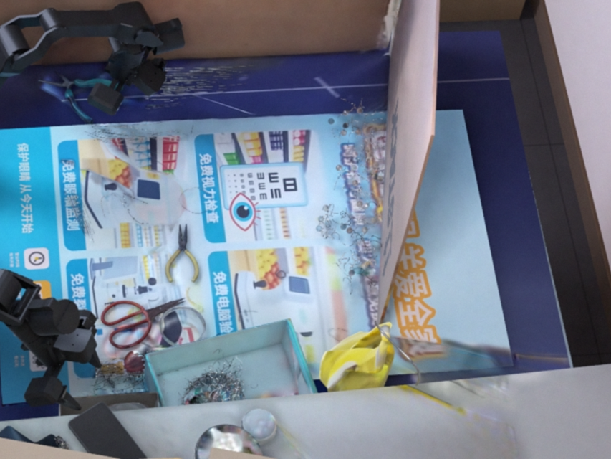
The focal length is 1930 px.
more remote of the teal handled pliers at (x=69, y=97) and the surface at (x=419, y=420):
the teal handled pliers at (x=69, y=97)
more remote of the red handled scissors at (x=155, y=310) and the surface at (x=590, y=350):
the surface at (x=590, y=350)
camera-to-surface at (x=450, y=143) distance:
12.9 ft
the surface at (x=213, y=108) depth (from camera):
12.8 ft
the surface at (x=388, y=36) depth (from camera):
13.1 ft
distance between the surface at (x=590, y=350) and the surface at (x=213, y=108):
4.0 ft
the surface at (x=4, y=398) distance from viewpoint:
11.5 ft
